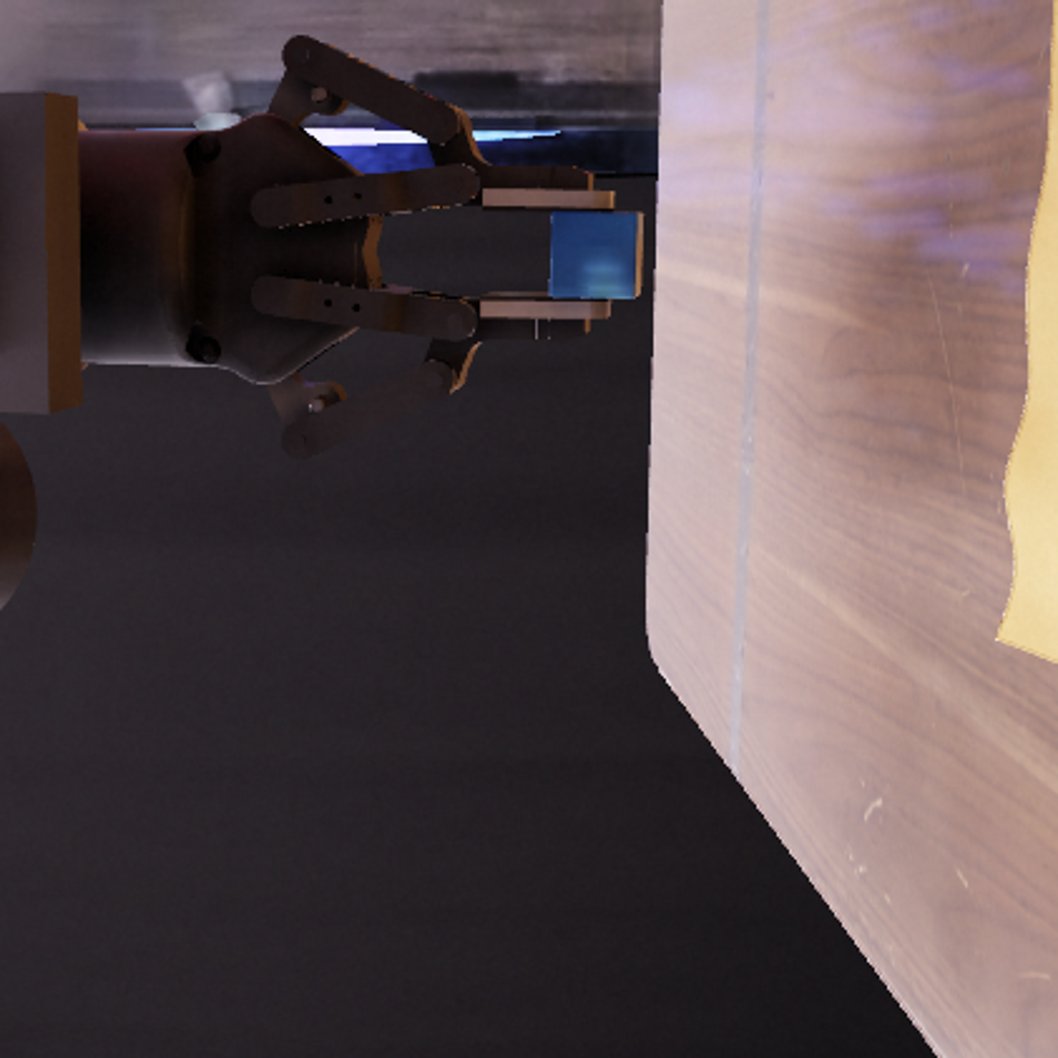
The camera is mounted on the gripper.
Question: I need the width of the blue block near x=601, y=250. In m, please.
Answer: 0.027 meters.

